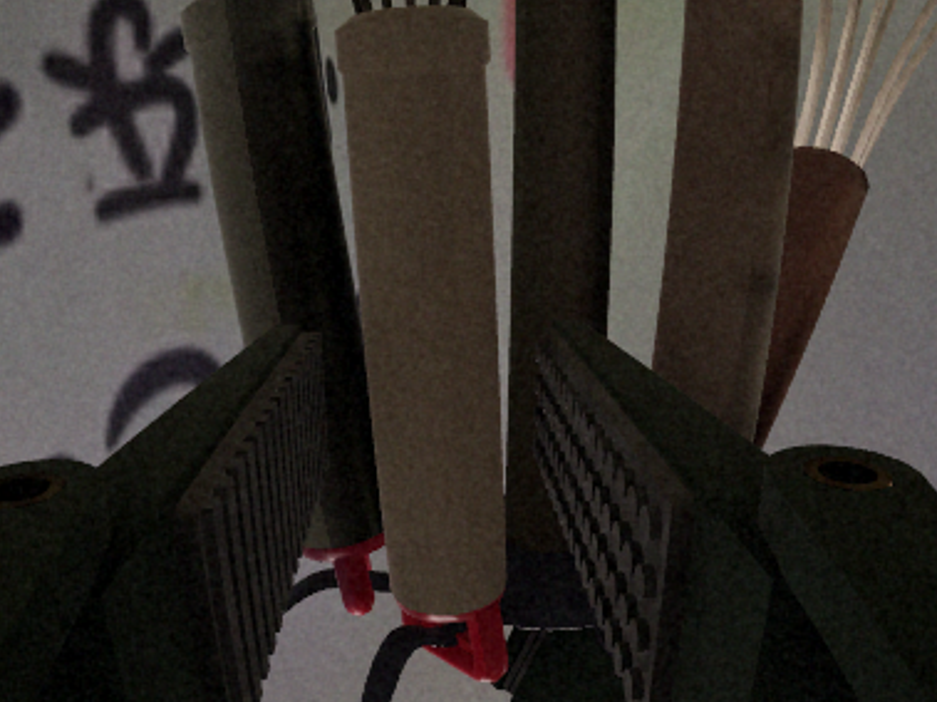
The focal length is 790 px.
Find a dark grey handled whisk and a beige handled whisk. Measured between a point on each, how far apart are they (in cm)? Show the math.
Dark grey handled whisk: pixel (278, 167), depth: about 12.3 cm
Beige handled whisk: pixel (457, 527), depth: about 12.3 cm
Offset in the image plane: about 6.5 cm
Depth offset = 12.3 - 12.3 = 0.0 cm
Total distance = sqrt(offset in the image plane^2 + depth offset^2) = sqrt(6.5^2 + 0.0^2) = 6.5 cm
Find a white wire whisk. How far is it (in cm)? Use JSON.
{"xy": [819, 219], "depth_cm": 14.5}
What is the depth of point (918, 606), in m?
0.030
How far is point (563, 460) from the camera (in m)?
0.100
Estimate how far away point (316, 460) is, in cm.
10.9
